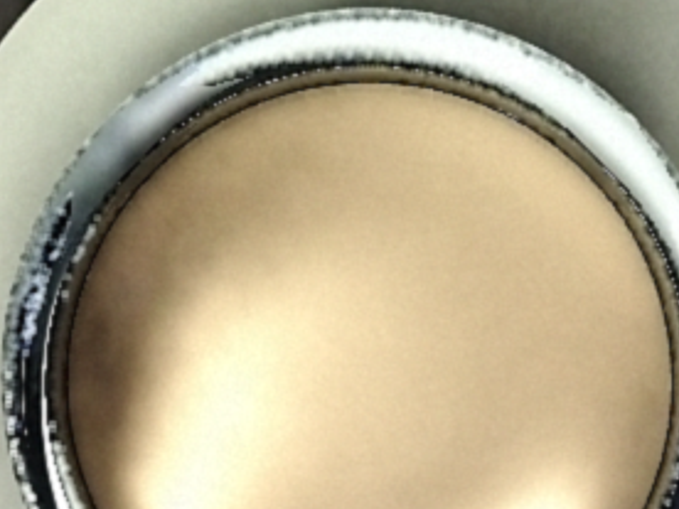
Distance of the point at (650, 195) from the lens (inches)? Return JSON.
Answer:
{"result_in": 4.5}
Using depth, how far is the point at (650, 195) from the point at (510, 210) (inches)? Return JSON.
Answer:
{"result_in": 0.3}
What's the range from the camera to the point at (436, 350) (inches)? Return JSON.
Answer:
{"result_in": 4.5}
camera to the point at (259, 303) distance pls
(Unit: inches) Return JSON.
Answer:
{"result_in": 4.5}
What's the distance from my viewpoint to the point at (510, 210) (inches)? Return JSON.
Answer:
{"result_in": 4.5}
What depth does the camera see the point at (584, 106) at (inches)? Return JSON.
Answer:
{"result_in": 4.5}
In this picture, how far from the camera is the point at (146, 394) (inches)? Return JSON.
Answer:
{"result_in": 4.5}
please estimate depth for the point at (446, 52)
(Unit: inches) Return JSON.
Answer:
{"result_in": 4.5}
